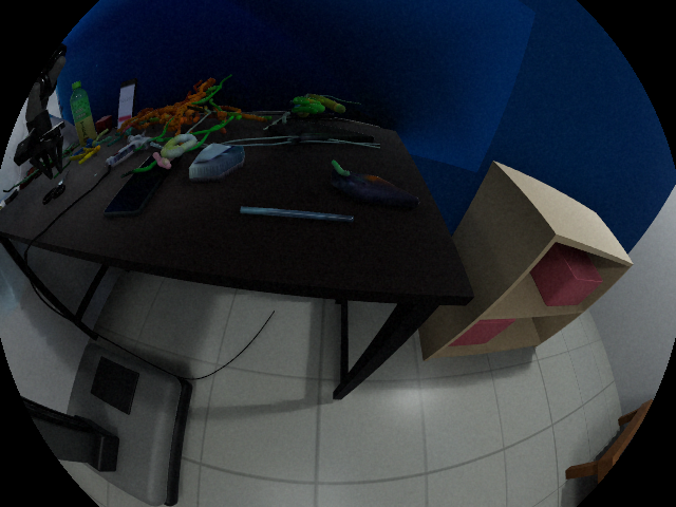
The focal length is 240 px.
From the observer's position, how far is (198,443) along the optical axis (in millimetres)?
544

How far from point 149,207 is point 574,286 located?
1.181 m

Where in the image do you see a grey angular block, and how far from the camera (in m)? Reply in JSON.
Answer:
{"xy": [216, 164], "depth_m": 0.268}

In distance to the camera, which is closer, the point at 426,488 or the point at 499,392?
the point at 426,488

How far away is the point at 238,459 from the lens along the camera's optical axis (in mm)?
542

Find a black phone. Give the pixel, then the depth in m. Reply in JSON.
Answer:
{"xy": [134, 205], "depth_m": 0.222}

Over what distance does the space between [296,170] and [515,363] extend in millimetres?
1330

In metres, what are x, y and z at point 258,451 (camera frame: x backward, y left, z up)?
(-0.580, 0.268, -0.665)

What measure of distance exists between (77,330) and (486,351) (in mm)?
1874

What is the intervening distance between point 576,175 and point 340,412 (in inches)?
50.26

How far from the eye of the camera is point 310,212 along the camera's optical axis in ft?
0.838

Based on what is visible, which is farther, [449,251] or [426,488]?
[426,488]

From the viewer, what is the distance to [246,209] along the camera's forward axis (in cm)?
24.5

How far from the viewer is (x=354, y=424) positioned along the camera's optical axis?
701 mm

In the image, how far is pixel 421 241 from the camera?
262 millimetres

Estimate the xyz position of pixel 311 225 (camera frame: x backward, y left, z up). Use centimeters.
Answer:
(-25.2, 2.9, 3.0)

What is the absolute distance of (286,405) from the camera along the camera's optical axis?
718 millimetres

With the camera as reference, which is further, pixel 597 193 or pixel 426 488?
pixel 597 193

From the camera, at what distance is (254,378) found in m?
0.762
